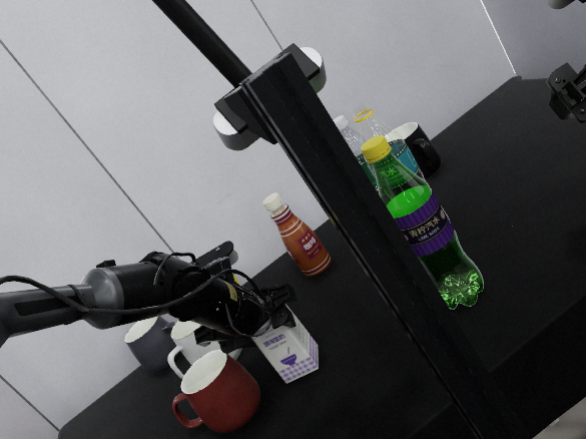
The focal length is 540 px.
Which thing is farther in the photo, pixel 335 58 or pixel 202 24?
pixel 335 58

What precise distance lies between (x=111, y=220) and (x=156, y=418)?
37.4cm

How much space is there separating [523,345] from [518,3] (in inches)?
30.13

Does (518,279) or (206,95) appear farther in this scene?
(206,95)

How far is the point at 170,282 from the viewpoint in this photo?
53.0 cm

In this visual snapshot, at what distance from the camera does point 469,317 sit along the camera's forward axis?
67.3 centimetres

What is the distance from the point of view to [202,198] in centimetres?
106.1

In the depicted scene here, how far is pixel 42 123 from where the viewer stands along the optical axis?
942mm

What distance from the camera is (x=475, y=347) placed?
62.7 cm

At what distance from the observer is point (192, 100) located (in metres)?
1.016

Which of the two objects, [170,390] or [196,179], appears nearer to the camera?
[170,390]

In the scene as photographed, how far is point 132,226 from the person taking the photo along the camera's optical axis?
102.9cm

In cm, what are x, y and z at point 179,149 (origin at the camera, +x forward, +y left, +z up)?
(102.7, 21.7, 13.3)

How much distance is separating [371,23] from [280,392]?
2.418 ft

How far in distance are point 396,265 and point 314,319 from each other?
51.7cm

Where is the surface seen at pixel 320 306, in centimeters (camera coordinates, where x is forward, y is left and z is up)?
(88.6, -4.4, -14.2)

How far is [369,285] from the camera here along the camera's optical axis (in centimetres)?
85.6
